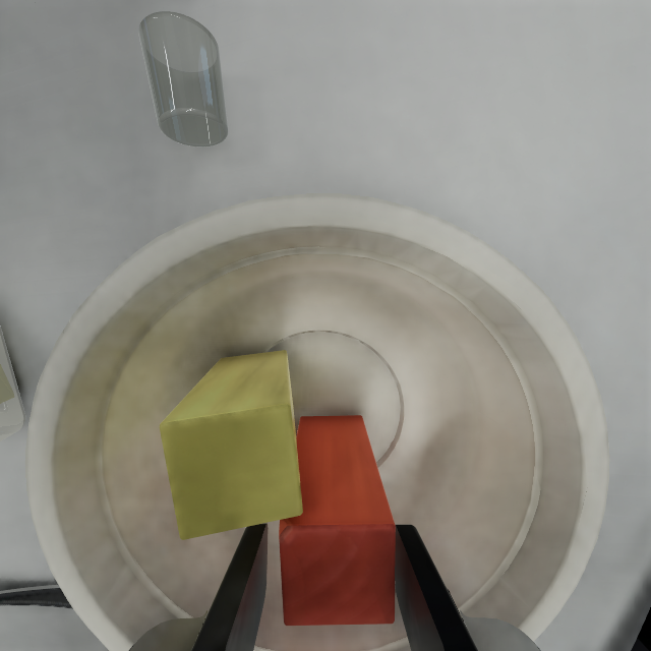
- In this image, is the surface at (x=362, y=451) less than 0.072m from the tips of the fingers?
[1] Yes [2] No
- 1
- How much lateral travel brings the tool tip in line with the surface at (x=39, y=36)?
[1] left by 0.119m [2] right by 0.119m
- 1
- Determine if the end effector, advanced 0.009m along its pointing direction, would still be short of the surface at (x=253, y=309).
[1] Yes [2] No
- 1
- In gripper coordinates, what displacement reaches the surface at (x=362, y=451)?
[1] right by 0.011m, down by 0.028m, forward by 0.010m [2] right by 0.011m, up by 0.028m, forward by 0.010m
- 2
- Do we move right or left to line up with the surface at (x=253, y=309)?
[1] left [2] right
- 1
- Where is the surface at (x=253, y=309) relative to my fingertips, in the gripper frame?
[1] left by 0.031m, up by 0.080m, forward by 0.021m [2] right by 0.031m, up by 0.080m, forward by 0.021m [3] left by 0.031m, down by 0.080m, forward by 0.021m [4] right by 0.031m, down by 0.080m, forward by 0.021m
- 1
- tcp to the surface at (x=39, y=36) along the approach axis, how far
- 0.011m.
